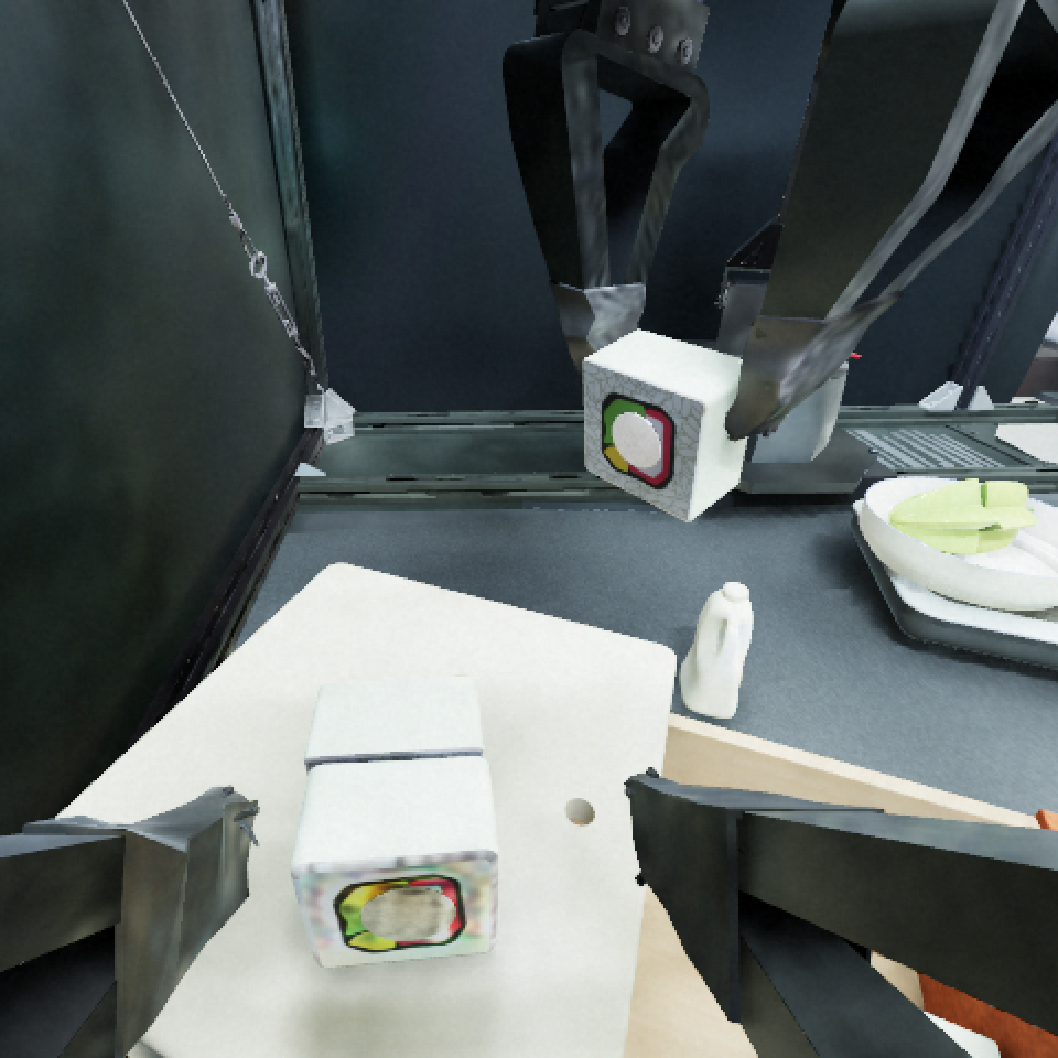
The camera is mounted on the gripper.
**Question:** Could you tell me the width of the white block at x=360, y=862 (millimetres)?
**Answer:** 36 mm

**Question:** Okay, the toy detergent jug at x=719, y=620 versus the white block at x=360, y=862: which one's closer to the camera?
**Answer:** the white block

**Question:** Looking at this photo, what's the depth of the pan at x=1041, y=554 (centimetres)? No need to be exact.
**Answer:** 36 cm

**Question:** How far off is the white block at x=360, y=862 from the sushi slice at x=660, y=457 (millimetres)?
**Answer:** 112 mm

